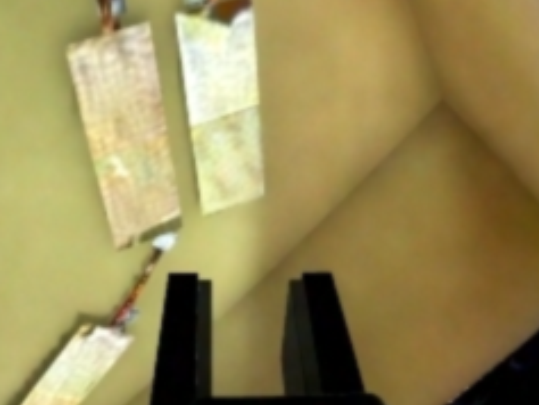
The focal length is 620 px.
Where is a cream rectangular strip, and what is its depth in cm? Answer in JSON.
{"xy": [217, 144], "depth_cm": 18.9}
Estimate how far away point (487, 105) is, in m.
0.189
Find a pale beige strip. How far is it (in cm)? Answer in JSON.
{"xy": [103, 71], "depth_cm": 16.1}
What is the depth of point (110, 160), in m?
0.176
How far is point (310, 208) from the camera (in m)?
0.229
